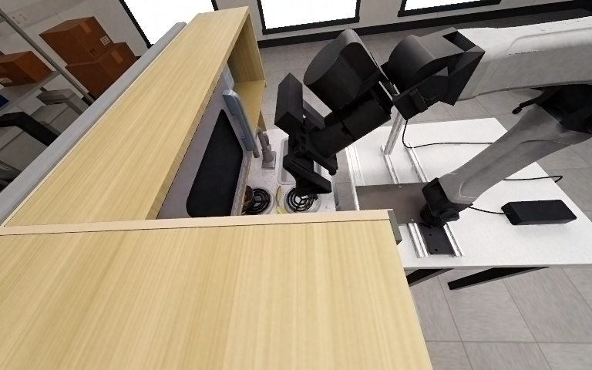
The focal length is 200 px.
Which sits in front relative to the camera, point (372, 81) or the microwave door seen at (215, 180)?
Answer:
point (372, 81)
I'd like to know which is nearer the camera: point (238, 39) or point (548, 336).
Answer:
point (238, 39)
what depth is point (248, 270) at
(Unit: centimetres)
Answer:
about 14.9 cm
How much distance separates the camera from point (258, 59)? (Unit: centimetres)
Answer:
about 68.7 cm
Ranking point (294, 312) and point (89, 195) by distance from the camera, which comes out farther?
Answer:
point (89, 195)
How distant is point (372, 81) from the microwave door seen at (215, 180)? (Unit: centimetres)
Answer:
about 27.7 cm
